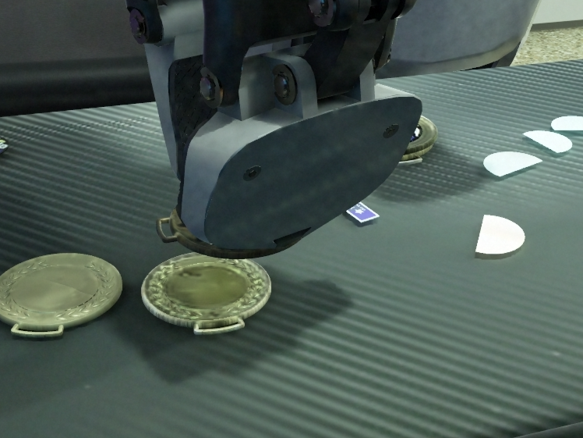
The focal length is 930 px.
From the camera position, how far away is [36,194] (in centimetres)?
32.3

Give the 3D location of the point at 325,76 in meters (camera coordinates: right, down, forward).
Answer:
(0.007, -0.030, 0.196)

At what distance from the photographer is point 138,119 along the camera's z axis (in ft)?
1.24

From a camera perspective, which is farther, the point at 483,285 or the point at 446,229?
the point at 446,229

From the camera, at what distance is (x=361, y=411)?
8.92 inches

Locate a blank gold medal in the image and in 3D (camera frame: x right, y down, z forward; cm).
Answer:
(176, 290), at (-3.3, 2.1, 26.8)

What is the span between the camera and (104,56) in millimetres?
1326

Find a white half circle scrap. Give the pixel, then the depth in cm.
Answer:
(574, 123), 36.9 cm

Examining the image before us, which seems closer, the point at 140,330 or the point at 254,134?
the point at 254,134

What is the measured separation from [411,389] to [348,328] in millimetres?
30

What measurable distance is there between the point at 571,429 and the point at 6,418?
13.3cm

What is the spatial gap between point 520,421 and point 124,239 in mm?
137

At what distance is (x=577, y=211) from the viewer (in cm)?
31.3

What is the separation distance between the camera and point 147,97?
1.33m

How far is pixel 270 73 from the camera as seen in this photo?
8.04 inches

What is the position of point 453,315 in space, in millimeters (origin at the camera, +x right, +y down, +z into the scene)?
(46, 27, 262)

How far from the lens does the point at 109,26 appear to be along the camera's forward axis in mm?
1438

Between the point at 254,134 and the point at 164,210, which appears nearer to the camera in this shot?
the point at 254,134

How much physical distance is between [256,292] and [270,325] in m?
0.01
